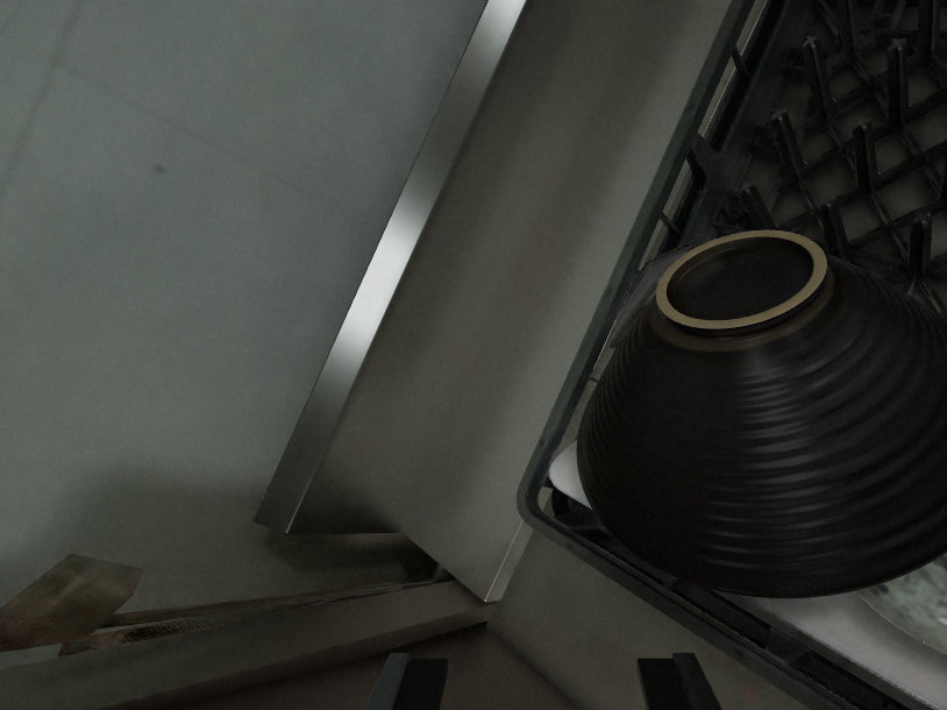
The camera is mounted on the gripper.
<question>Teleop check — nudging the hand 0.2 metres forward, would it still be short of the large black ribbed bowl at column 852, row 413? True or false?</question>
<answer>False</answer>
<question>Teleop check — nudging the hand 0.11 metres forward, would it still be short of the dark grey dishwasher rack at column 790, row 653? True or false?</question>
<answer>True</answer>
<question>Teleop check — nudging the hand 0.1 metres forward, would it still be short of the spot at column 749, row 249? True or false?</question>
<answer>True</answer>
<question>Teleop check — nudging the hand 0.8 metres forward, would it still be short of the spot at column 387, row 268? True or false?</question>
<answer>False</answer>
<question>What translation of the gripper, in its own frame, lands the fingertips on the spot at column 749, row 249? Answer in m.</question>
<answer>0.115 metres right, 0.097 metres up, 0.220 metres forward</answer>
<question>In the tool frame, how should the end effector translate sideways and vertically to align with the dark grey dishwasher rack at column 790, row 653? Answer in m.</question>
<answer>0.145 metres right, 0.132 metres down</answer>
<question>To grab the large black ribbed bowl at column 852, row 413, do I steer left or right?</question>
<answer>Right</answer>
